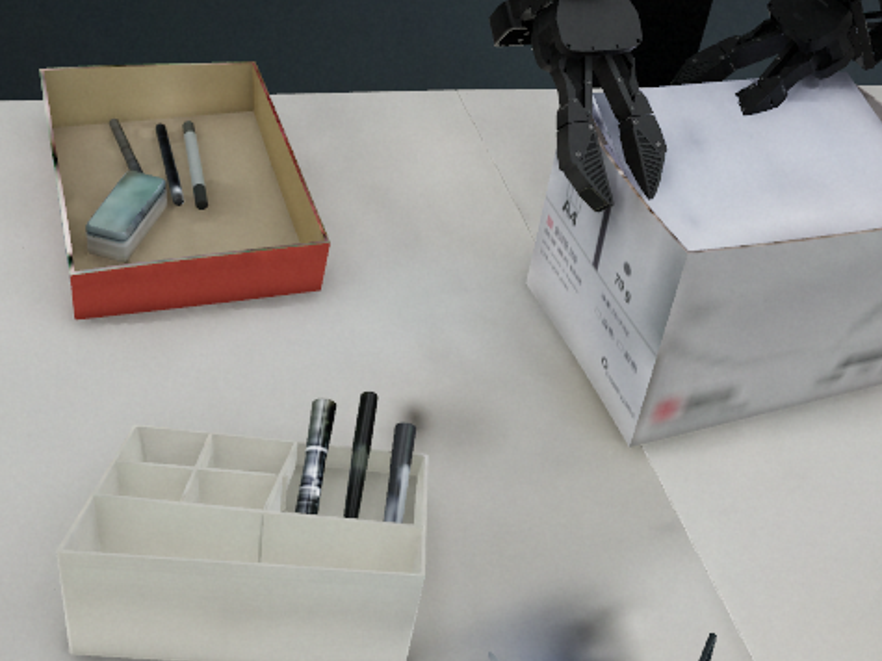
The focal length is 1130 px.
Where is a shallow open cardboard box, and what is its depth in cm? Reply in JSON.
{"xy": [242, 142], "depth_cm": 126.1}
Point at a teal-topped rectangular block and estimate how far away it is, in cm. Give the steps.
Pixel: (117, 240)
Edges: (97, 256), (154, 176)
Size in pixels = √((154 - 97)² + (256 - 176)²) = 98 px
True size ≈ 10.0 cm
Distance from the camera = focal length × true size / size in pixels = 1130 × 10.0 / 98 = 115.3 cm
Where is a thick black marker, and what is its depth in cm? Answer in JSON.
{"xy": [314, 481], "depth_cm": 83.2}
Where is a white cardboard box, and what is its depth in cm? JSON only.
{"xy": [769, 322], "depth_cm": 97.1}
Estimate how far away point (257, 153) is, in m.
1.25
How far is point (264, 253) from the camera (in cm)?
102.4
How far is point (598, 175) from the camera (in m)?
0.95
